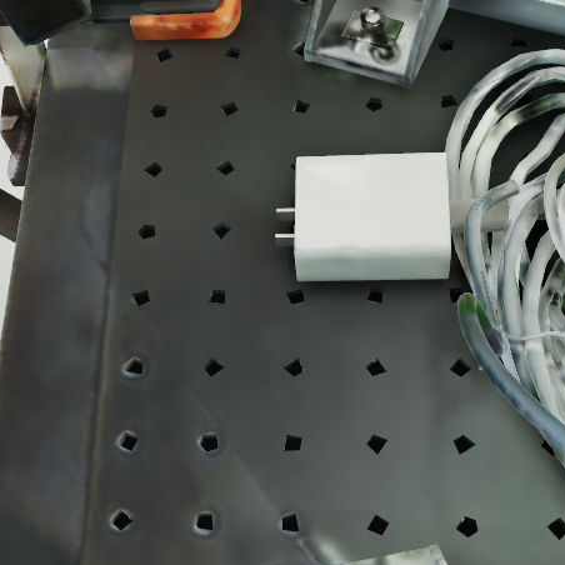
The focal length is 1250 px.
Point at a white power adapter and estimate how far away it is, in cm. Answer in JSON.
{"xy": [399, 223], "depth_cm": 38.7}
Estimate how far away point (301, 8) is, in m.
0.460
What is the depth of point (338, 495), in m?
0.369
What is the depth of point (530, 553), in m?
0.353
